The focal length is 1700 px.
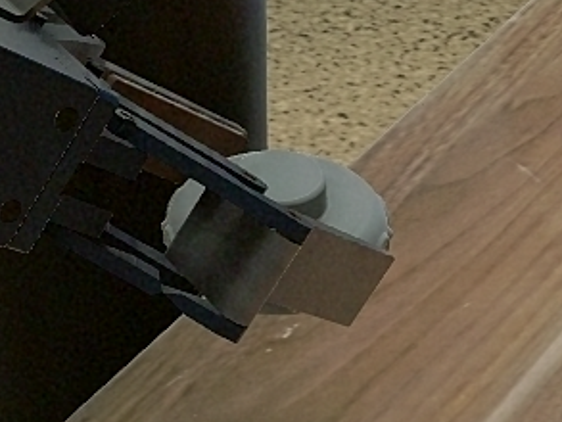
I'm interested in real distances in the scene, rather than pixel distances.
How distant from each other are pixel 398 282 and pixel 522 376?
60 millimetres

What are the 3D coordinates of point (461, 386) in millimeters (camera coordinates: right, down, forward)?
(56, 55, 540)

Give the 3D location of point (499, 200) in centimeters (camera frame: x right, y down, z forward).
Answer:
(7.8, -0.4, 61.9)

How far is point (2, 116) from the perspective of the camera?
34.1 centimetres

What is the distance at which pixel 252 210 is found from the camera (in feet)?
1.224

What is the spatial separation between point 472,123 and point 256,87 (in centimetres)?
10.4

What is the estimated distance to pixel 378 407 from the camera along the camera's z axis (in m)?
0.532

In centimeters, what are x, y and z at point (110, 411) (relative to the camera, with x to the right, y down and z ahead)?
(-5.3, 6.3, 53.0)

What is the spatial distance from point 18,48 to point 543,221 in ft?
1.008

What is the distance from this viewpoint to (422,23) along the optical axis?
96.26 inches

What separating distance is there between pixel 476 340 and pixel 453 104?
0.461ft

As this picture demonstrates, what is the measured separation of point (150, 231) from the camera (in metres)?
0.705

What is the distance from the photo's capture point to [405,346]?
55.5 centimetres

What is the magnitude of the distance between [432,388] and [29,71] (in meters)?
0.237

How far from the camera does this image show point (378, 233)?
452 mm

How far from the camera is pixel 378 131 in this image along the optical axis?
87.59 inches

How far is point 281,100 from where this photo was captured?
90.03 inches
